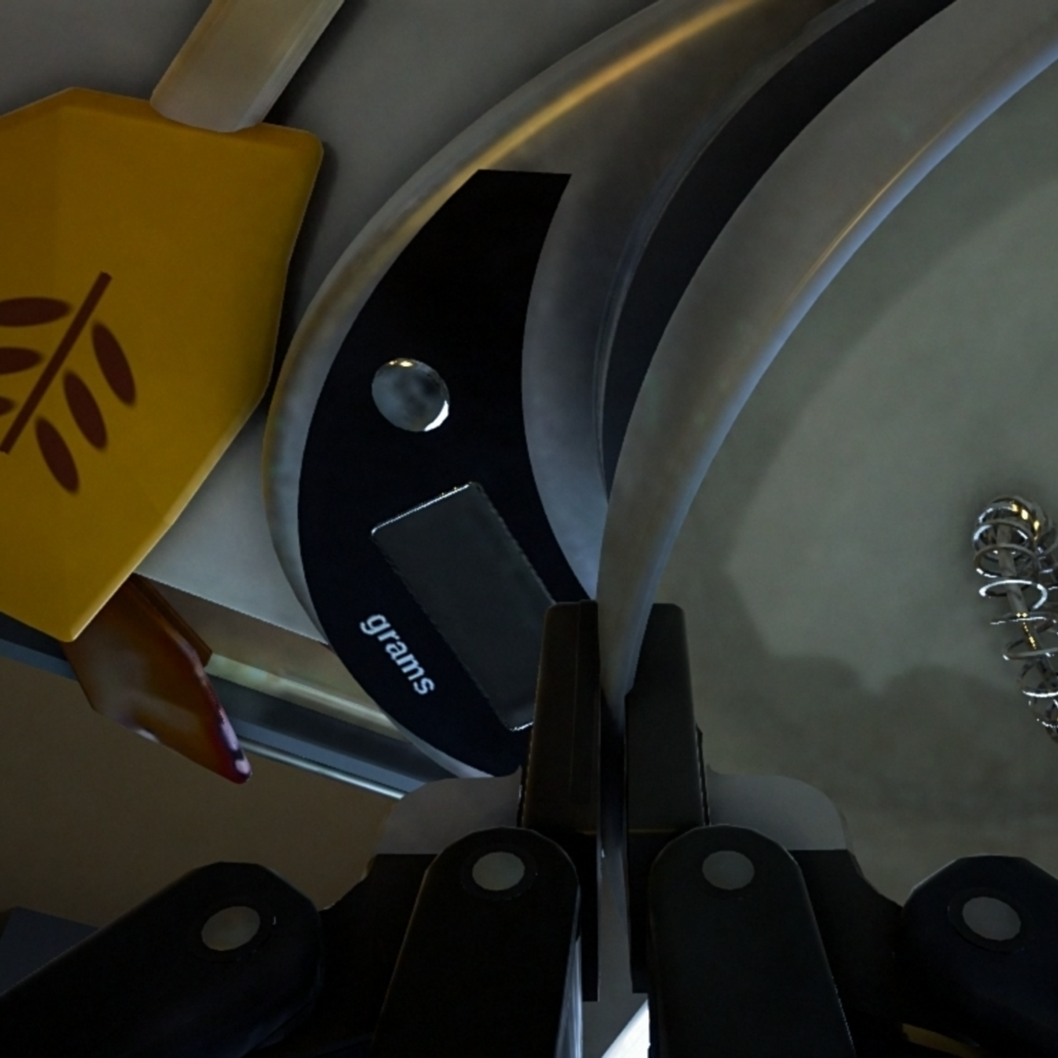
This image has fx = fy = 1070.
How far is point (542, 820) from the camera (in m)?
0.089
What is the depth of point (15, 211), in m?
0.173
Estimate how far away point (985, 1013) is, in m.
0.070
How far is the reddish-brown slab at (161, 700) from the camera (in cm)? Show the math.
Actual size ≈ 8.1 cm
Opposite edges: (130, 730), (210, 657)
Size in pixels = √((210 − 130)² + (730 − 657)²) = 108 px
Distance = focal length × actual size ÷ size in pixels = 1070 × 8.1 ÷ 108 = 80.2 cm
